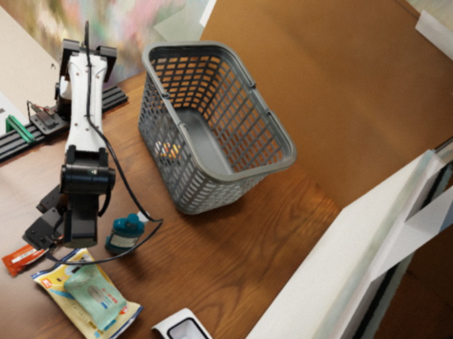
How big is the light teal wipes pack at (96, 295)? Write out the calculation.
Actual size ≈ 13.1 cm
Opposite edges: (76, 272), (115, 317)
Size in the image = √((115 − 76)² + (317 − 272)²) = 60 px
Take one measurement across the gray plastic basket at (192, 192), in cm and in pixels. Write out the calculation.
Actual size ≈ 36.1 cm
Opposite edges: (147, 150), (255, 82)
Size in the image = √((255 − 147)² + (150 − 82)²) = 128 px
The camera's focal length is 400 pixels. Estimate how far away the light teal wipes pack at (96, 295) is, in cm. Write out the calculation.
Depth = focal length × actual size ÷ size in the image = 400 × 13.1 ÷ 60 = 87.3 cm
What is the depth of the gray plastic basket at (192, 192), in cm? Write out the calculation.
Depth = focal length × actual size ÷ size in the image = 400 × 36.1 ÷ 128 = 112.8 cm
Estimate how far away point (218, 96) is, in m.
1.442
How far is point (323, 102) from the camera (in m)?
1.249
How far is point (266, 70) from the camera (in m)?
1.342
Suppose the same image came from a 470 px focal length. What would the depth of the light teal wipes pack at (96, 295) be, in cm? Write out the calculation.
Depth = focal length × actual size ÷ size in the image = 470 × 13.1 ÷ 60 = 102.6 cm
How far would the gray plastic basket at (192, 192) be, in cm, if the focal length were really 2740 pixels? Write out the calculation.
Depth = focal length × actual size ÷ size in the image = 2740 × 36.1 ÷ 128 = 772.8 cm
